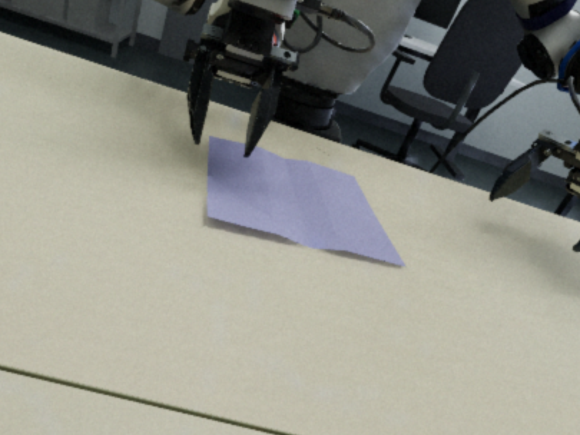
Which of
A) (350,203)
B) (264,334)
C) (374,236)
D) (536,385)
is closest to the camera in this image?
(264,334)

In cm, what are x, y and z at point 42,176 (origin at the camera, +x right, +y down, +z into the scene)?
(-15.2, -2.5, 28.7)

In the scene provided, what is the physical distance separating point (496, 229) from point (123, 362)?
396 millimetres

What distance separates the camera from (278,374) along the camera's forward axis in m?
0.220

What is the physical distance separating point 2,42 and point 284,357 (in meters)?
0.435

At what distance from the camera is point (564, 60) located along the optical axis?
21.69 inches

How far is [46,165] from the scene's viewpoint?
0.300 metres

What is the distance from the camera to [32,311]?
20.1cm

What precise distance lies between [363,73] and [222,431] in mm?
487

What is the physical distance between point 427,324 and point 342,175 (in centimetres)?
19.6

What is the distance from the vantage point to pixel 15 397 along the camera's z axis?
16.7 cm

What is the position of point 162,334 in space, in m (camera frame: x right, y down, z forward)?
(-0.058, 0.053, 0.216)

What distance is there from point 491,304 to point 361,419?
175 mm

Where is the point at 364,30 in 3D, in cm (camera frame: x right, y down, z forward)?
(5.7, -14.2, 36.1)

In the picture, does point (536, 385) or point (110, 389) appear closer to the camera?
point (110, 389)

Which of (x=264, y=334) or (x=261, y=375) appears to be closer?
(x=261, y=375)

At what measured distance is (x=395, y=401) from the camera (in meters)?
0.232

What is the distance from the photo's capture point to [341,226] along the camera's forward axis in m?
0.361

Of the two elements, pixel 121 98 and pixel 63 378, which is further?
pixel 121 98

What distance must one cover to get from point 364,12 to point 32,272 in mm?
449

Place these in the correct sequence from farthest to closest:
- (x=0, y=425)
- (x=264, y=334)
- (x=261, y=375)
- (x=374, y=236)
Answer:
(x=374, y=236)
(x=264, y=334)
(x=261, y=375)
(x=0, y=425)

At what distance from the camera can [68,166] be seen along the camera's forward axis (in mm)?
307

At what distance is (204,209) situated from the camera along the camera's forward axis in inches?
12.61
